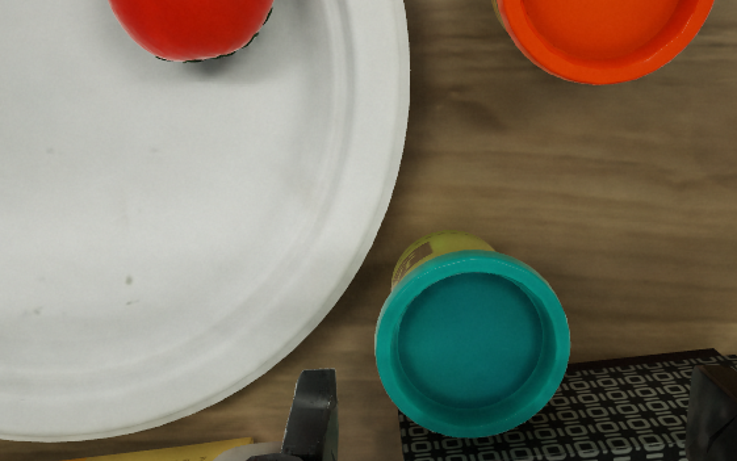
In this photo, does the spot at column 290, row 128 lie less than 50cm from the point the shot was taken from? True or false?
True.
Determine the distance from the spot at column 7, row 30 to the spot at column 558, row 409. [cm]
20
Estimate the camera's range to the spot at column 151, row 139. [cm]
24
